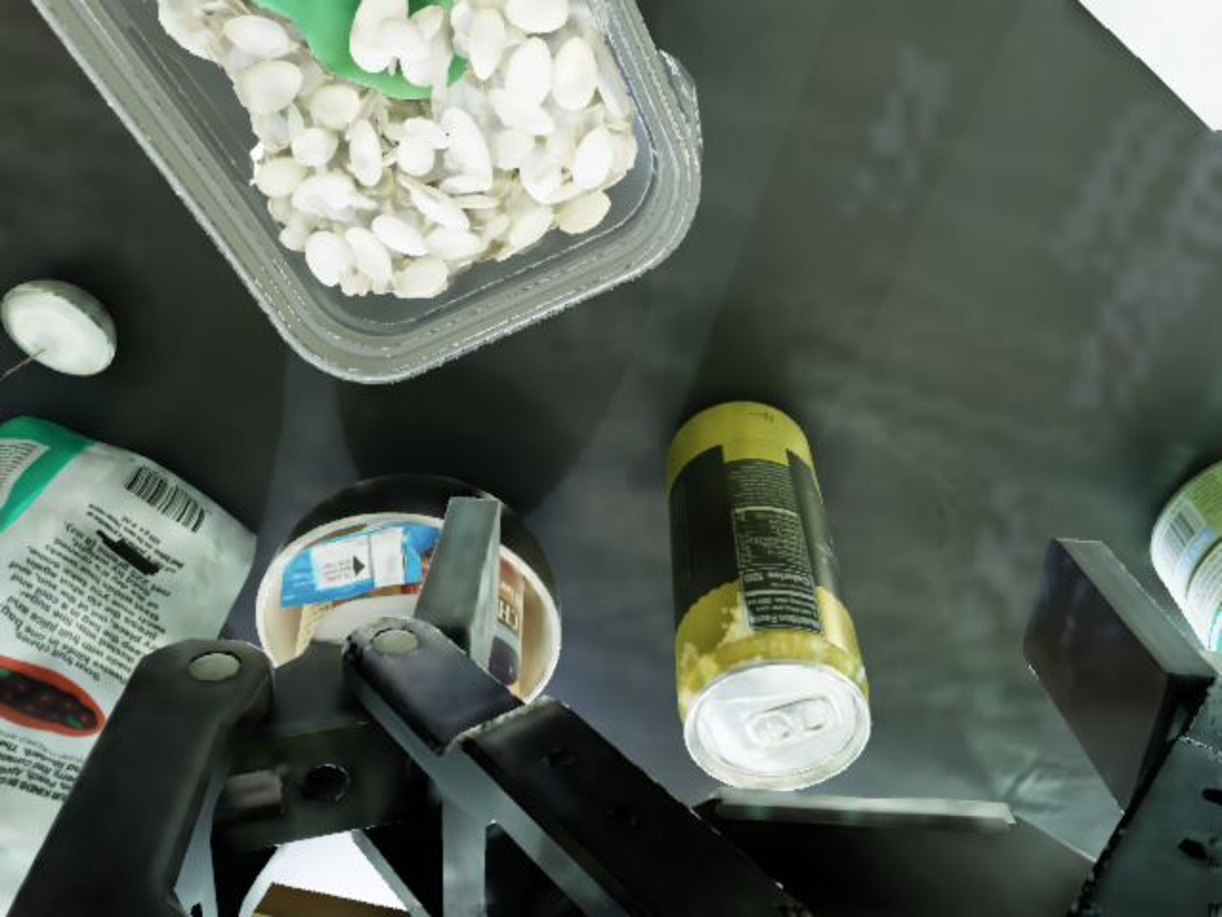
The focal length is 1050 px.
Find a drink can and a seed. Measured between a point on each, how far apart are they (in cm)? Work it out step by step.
Drink can: pixel (753, 625), depth ≈ 30.4 cm
Seed: pixel (363, 21), depth ≈ 29.4 cm
Gap across the image ≈ 20.2 cm
Depth gap = 30.4 - 29.4 = 1.0 cm
Distance = √(gap across the image² + depth gap²) = √(20.2² + 1.0²) = 20.2 cm
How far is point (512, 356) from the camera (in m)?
0.403
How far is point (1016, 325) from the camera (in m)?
0.392
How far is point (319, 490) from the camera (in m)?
0.440
